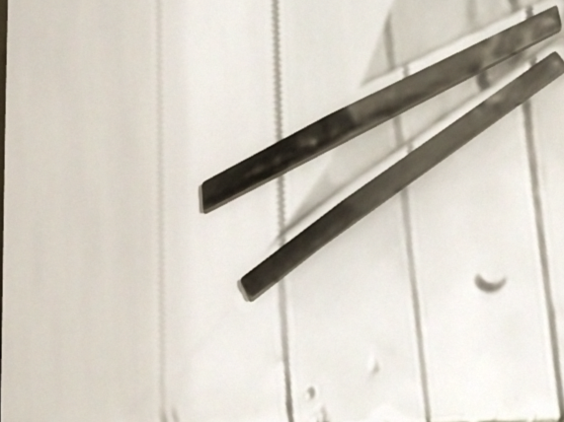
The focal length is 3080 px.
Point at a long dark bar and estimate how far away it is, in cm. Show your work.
Position in the image: (392, 184)
Edge pixels: (243, 290), (561, 57)
Apparent size = √((561 − 243)² + (290 − 57)²) = 394 px
True size ≈ 29.4 cm
Distance from the camera = focal length × true size ÷ apparent size = 3080 × 29.4 ÷ 394 = 229.8 cm
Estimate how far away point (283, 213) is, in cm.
219.4
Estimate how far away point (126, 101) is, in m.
2.233
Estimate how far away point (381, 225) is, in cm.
219.1
